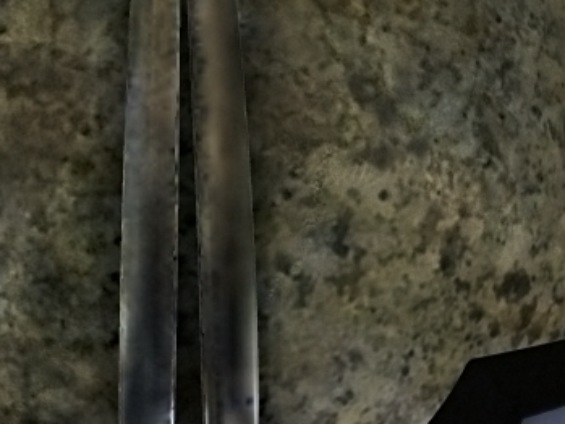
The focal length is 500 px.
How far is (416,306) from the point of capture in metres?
0.163

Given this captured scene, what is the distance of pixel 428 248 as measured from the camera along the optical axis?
162 mm

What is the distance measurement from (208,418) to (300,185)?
0.073 meters

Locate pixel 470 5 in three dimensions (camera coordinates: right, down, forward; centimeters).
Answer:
(7.0, -6.9, 16.1)

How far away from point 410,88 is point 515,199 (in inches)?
2.27

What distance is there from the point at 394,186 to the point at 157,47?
83 mm

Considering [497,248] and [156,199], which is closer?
[156,199]

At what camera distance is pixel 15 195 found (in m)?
0.128

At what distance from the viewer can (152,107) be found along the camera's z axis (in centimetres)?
12.1

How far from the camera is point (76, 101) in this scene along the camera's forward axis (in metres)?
0.130

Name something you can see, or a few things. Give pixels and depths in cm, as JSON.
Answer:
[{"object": "steel skimmer", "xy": [227, 416], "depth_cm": 13.6}, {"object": "silver utensil", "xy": [144, 295], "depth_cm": 12.6}]

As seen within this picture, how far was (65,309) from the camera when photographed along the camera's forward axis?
134mm

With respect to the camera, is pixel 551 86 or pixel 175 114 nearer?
pixel 175 114

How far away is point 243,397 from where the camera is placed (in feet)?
0.448

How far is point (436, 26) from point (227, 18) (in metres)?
0.075

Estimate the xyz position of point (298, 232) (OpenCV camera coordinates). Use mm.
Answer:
(5, 6, 150)

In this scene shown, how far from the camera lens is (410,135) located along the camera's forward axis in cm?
15.7
